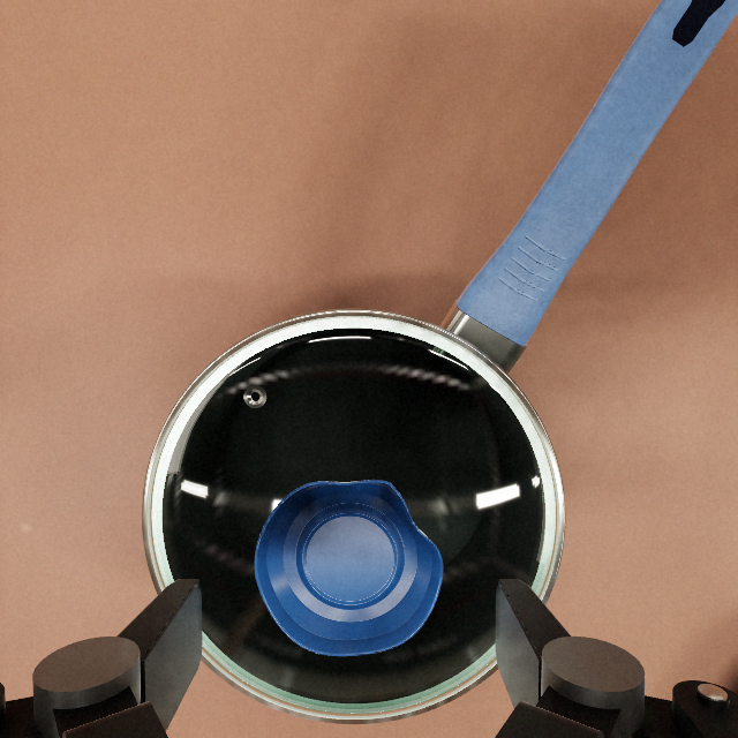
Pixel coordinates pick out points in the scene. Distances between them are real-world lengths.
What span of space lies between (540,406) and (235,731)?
25.9 cm

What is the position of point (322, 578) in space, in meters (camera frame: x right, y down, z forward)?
(-0.016, 0.071, 0.192)

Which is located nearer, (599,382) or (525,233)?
(525,233)

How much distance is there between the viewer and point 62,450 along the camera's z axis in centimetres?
31.8

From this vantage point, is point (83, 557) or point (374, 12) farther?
point (83, 557)

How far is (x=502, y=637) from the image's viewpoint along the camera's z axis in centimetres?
14.1

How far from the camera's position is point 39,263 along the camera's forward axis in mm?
311

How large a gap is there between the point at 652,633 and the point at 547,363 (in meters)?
0.169

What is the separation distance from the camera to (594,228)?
218 millimetres

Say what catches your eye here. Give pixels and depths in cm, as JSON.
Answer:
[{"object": "glass pan lid", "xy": [367, 443], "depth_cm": 20.9}, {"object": "black saucepan", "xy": [584, 182], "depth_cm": 21.4}]

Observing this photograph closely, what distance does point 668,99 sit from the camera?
21.1 cm

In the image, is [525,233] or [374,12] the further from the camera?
[374,12]

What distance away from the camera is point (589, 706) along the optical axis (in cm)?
9.5

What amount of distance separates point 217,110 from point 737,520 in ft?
1.213

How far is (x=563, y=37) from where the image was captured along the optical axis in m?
0.302

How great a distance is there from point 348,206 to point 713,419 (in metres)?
0.236

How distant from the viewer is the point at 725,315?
31.2 cm

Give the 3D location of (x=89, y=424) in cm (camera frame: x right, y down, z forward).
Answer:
(-15.8, 3.2, 31.7)
